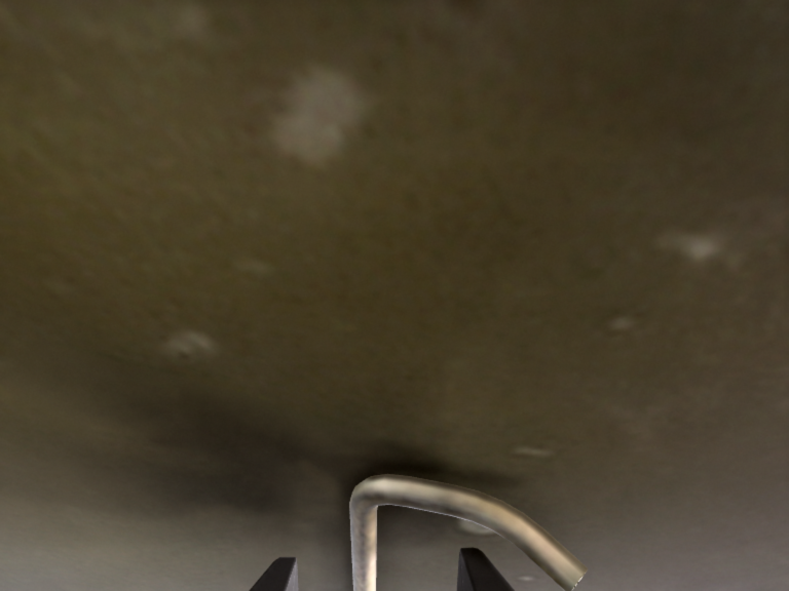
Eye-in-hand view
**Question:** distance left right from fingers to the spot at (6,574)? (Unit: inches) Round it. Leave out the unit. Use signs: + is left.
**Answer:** +3

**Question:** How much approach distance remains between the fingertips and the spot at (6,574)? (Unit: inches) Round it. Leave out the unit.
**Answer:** 1

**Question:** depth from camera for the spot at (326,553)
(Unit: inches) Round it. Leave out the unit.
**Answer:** 5

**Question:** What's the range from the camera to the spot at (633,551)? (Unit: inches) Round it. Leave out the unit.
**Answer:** 5

